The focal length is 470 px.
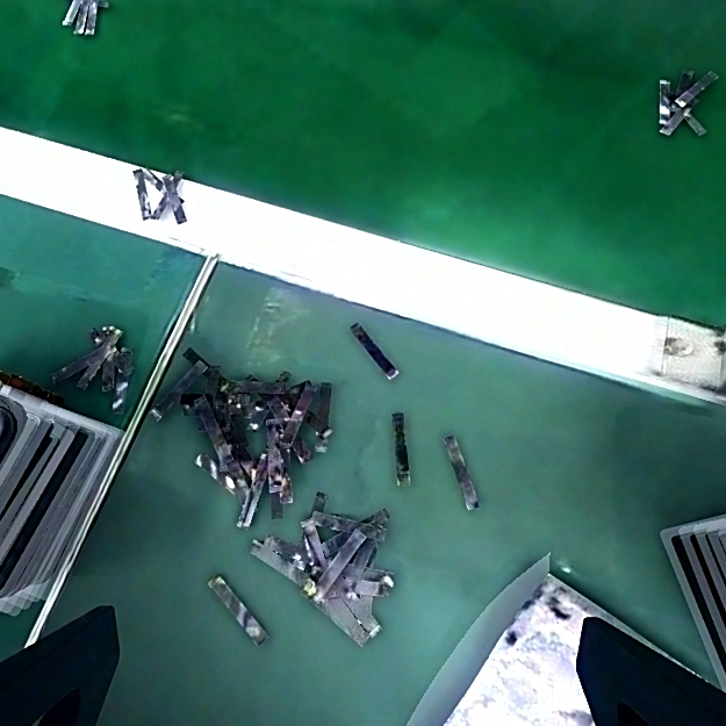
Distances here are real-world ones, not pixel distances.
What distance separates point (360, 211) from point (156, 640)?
0.980 feet

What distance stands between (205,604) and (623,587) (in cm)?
23.4

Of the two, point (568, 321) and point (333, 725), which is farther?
point (568, 321)

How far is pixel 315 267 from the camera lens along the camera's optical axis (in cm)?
31.9

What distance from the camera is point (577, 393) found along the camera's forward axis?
0.301 m

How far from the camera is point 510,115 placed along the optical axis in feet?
1.214

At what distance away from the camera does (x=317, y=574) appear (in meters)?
0.259

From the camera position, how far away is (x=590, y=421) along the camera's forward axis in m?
0.296

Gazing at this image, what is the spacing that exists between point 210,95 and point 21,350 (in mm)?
239

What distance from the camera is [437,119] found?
0.367m

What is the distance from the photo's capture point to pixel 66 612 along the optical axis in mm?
250

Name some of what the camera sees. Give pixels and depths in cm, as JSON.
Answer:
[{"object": "white rail", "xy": [45, 181], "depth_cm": 33.1}]

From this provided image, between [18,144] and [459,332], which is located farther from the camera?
[18,144]

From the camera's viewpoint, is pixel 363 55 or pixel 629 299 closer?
pixel 629 299

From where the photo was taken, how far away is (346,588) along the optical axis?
10.20 inches

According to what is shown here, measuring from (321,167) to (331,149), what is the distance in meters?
0.019

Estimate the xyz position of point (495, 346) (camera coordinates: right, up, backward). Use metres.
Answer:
(0.085, 0.010, -0.308)

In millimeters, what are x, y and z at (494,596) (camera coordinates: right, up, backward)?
(73, -131, -264)
